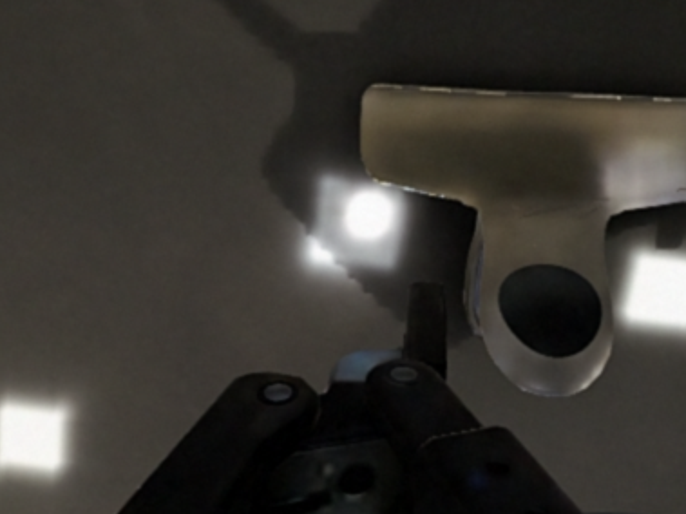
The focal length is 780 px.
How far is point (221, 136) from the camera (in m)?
0.205
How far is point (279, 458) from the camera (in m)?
0.103
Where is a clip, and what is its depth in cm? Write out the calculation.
Location: (547, 247)
Opposite edges: (529, 392), (543, 92)
Span in the image = √((543 − 529)² + (392 − 92)²) = 300 px
Real span ≈ 7.2 cm
Distance = focal length × real span / span in the image = 780 × 7.2 / 300 = 18.7 cm
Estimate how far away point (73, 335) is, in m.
0.221
